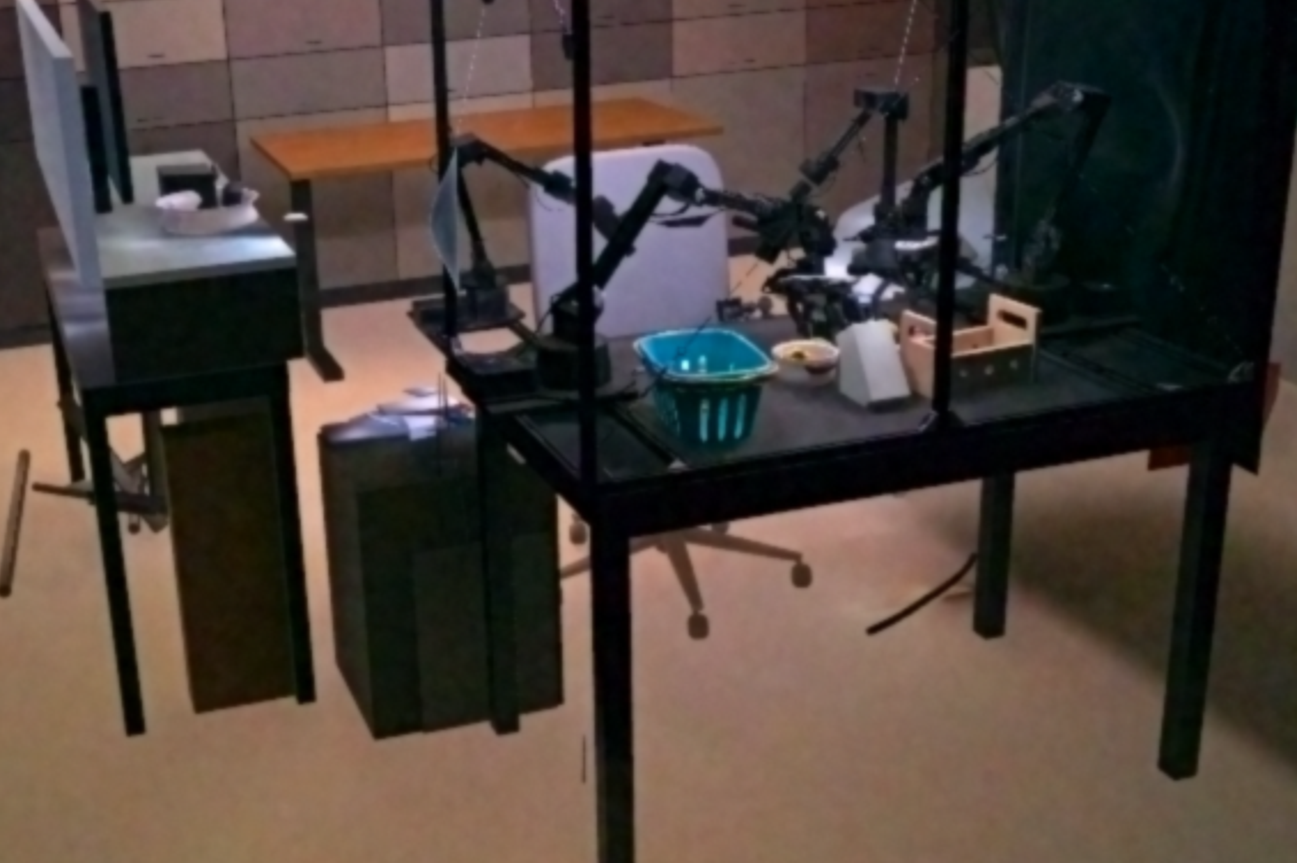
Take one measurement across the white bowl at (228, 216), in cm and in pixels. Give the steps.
True size ≈ 18.7 cm
Edges: (163, 215), (254, 208)
Size in pixels = √((254 - 163)² + (215 - 208)²) = 91 px
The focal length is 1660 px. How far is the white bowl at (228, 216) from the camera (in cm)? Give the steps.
Distance = focal length · true size / size in pixels = 1660 · 18.7 / 91 = 341.1 cm
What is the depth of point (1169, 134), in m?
3.117
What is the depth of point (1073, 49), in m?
3.182
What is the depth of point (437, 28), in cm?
299.9
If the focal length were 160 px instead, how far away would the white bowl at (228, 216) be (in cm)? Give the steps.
Distance = focal length · true size / size in pixels = 160 · 18.7 / 91 = 32.9 cm
